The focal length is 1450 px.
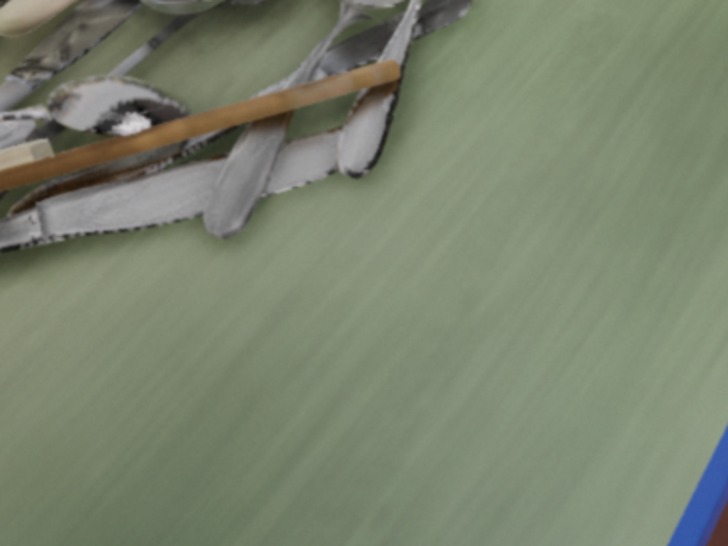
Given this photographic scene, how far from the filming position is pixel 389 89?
18.63 inches

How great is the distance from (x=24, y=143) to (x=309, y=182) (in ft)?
0.300

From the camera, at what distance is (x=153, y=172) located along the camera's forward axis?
446 mm

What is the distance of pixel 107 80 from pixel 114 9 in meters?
0.066

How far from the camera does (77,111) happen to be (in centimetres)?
44.6

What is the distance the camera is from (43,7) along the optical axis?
0.486 m

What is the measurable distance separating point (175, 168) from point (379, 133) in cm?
6.6

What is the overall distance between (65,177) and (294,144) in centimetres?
7.3

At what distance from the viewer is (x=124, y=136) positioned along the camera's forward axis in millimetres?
443

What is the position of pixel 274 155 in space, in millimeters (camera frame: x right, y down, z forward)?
(-28, -37, 451)

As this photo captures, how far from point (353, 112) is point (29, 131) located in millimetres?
103

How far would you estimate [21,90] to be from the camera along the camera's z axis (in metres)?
0.477

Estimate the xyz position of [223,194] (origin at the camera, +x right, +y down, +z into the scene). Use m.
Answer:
(-0.043, -0.024, 0.438)

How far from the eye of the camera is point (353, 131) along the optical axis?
0.461 meters

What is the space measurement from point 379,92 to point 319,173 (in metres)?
0.040

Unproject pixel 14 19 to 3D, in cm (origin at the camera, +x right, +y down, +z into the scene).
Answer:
(-11.8, -8.5, 48.1)

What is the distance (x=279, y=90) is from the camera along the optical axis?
1.568 ft

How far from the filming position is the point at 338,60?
49.2 centimetres
